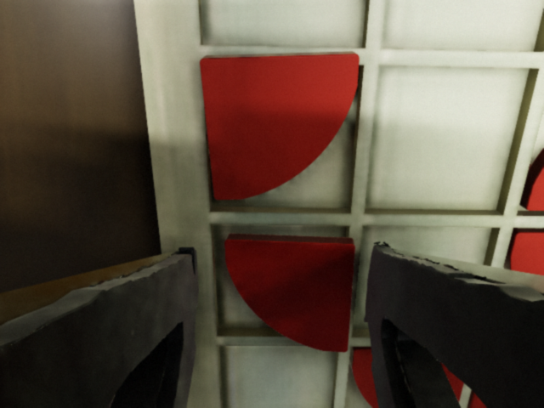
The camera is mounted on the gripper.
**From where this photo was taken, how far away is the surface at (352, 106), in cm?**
I'd estimate 7.0 cm.

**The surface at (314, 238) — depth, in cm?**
Depth: 7.7 cm.

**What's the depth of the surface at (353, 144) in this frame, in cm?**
It's roughly 7.3 cm from the lens.

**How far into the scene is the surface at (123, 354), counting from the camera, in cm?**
Looks like 3.7 cm.

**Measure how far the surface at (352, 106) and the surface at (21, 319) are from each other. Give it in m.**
roughly 0.059 m

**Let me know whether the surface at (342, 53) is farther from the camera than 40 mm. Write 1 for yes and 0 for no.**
1

